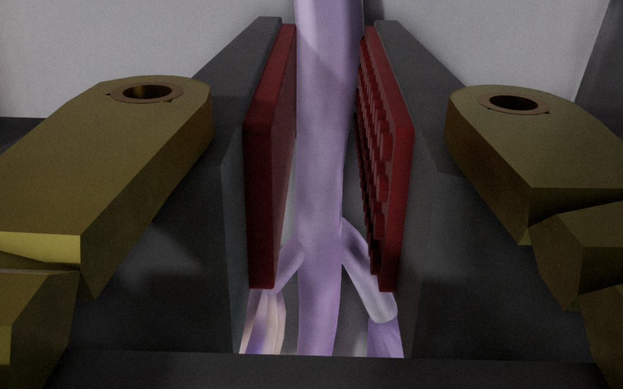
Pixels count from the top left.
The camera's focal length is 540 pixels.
Question: Is the distance from the camera to pixel (344,14) greater than the distance to pixel (364,343)? (yes/no)
Answer: no

Question: pixel (394,109) further from lens than pixel (52,94)
(yes/no)
Answer: no

Question: For this image, is the camera closer to pixel (223,73) or not, when compared with pixel (35,69)? (yes/no)
Answer: yes

Question: What is the depth value of pixel (65,97)? Reply in plain English.
Answer: Approximately 5.6 inches.

Question: how far apart pixel (394,109) and pixel (52,94)
Reply in plain English.
Answer: Best guess: 4.5 inches.

